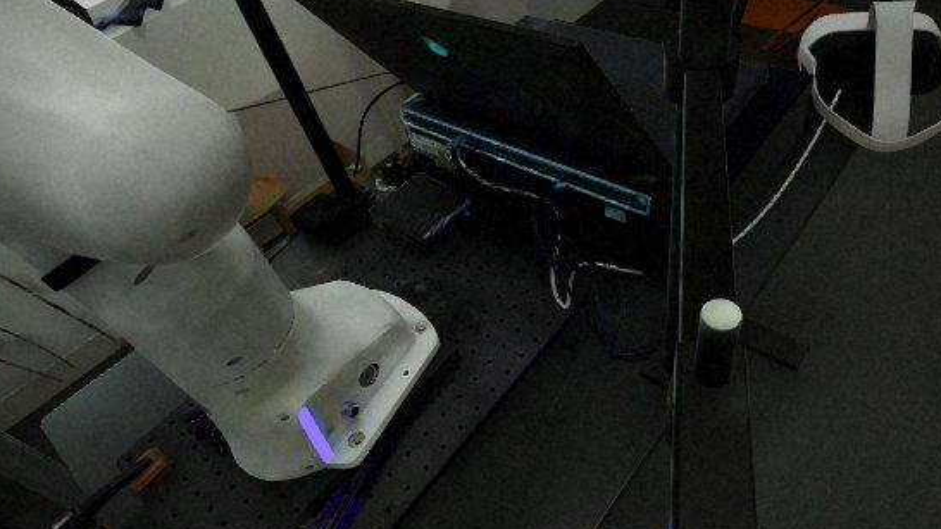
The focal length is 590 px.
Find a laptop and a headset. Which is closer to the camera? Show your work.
Laptop: at (567, 128), depth ≈ 64.1 cm
Headset: at (850, 56), depth ≈ 87.9 cm
Compare the depths: 64.1 < 87.9
Closer to the camera: laptop
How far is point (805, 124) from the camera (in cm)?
87.4
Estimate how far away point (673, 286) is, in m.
0.505
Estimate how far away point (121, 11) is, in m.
1.528
